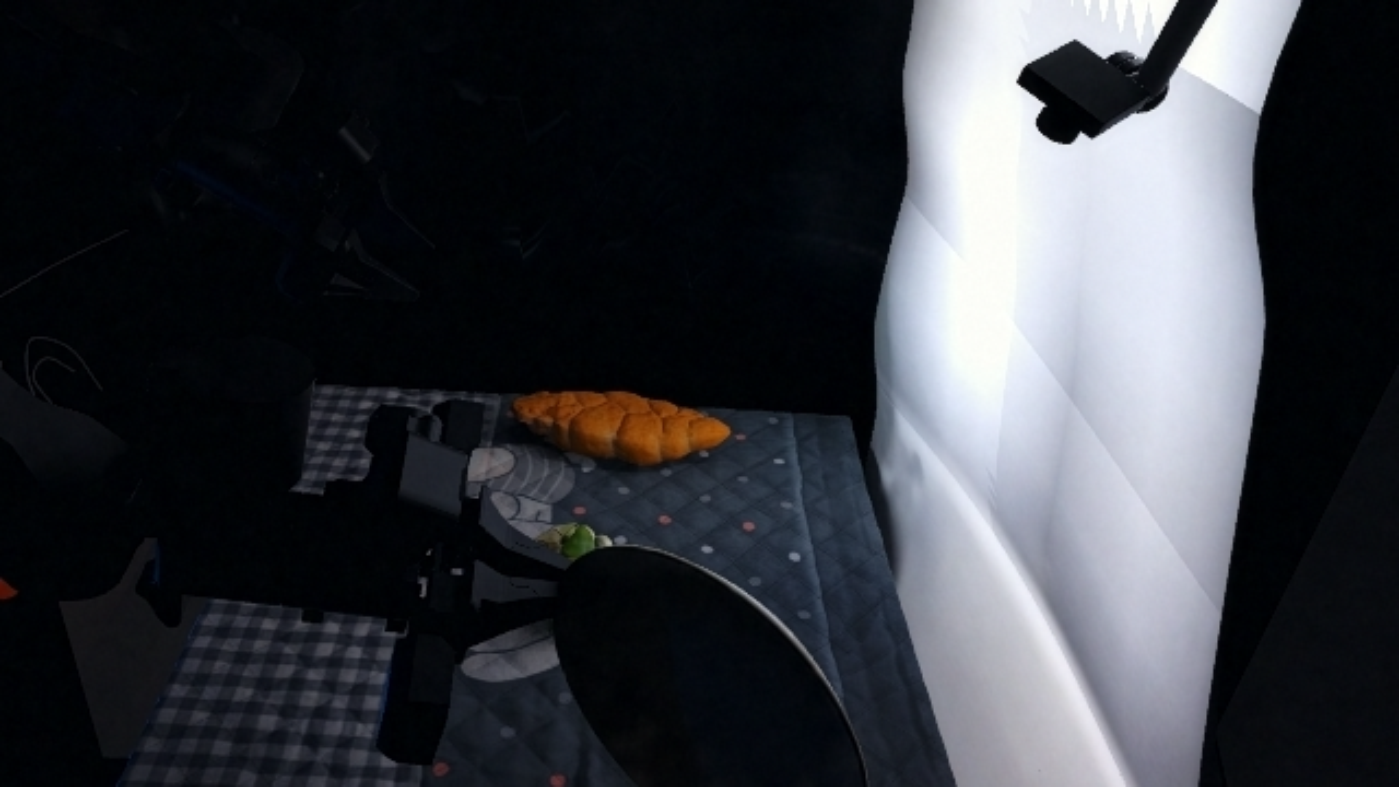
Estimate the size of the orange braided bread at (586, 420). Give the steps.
Actual span: about 18.3 cm
Edges: (509, 408), (721, 442)
Span in pixels = sqrt((721 - 509)^2 + (442 - 408)^2) = 215 px
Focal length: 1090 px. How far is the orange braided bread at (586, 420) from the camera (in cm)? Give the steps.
Distance from the camera = focal length * actual span / span in pixels = 1090 * 18.3 / 215 = 92.8 cm
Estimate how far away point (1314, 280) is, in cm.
86.8
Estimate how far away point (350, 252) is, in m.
0.840
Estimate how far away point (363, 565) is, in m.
0.512
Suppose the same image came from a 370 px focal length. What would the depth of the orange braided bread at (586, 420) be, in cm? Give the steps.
Distance from the camera = focal length * actual span / span in pixels = 370 * 18.3 / 215 = 31.5 cm
